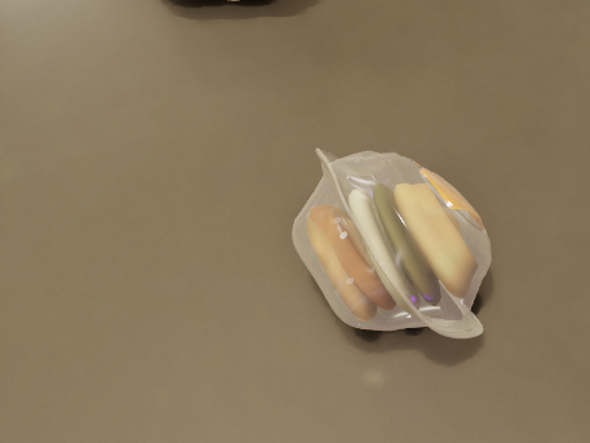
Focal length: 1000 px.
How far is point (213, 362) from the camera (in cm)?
20.3
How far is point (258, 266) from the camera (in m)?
0.214
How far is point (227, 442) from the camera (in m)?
0.195
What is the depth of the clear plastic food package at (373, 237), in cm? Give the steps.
True span: about 3.8 cm
Opposite edges: (291, 230), (490, 249)
Apparent span = sqrt((490 - 291)^2 + (249 - 230)^2) = 200 px
Depth = focal length * true span / apparent span = 1000 * 3.8 / 200 = 19.0 cm
